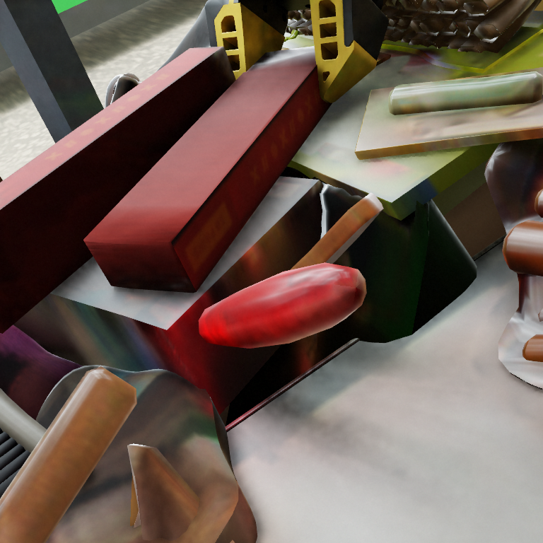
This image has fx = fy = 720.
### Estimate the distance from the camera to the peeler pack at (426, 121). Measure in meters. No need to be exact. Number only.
0.38

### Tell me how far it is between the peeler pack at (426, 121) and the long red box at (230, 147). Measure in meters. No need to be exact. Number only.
0.11

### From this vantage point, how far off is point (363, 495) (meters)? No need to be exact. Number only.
0.28

